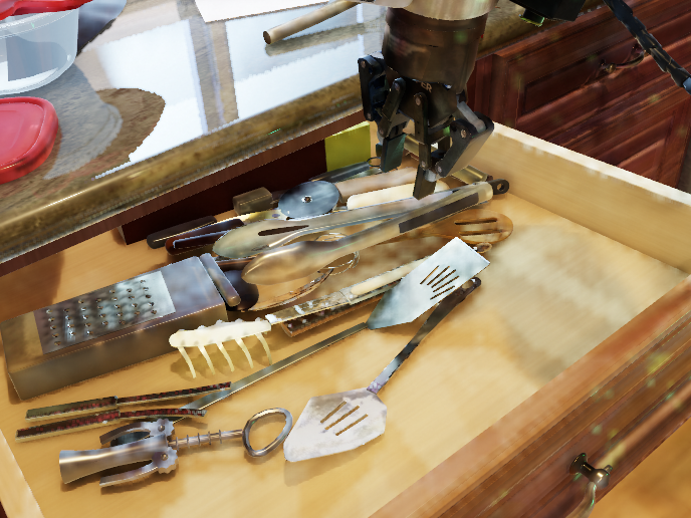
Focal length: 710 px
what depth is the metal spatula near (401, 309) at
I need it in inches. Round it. 25
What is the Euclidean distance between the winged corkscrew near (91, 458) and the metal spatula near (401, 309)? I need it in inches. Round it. 11
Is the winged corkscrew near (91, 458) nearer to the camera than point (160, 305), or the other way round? winged corkscrew near (91, 458)
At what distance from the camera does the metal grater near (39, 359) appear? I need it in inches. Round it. 22
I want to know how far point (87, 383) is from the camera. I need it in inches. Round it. 23
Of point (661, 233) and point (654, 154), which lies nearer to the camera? point (661, 233)
